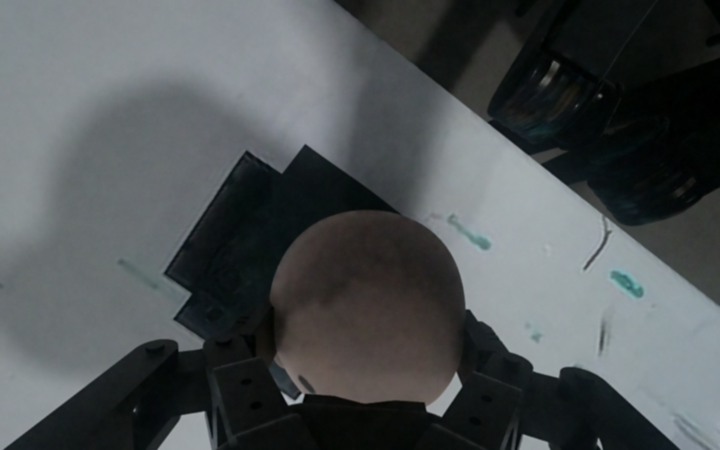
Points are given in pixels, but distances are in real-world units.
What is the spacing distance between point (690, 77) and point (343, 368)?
1.027m

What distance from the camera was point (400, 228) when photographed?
13.3 centimetres

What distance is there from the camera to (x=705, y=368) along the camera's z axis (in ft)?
0.745

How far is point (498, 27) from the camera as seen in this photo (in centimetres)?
88.5

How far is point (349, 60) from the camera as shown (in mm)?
206

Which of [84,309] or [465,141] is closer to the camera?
[465,141]

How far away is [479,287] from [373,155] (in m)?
0.114

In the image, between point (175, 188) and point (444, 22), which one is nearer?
point (175, 188)

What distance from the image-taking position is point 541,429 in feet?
0.315

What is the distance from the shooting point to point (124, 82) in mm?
211

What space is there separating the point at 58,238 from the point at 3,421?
6.04 inches

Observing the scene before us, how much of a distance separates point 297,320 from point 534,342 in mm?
184

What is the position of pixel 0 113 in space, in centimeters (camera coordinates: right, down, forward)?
(-23.6, -7.3, 21.6)

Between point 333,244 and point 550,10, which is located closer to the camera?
point 333,244

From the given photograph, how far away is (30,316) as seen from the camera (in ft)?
0.774

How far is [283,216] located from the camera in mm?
220

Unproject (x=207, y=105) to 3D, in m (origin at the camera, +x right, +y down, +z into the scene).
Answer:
(-0.098, -0.077, 0.212)
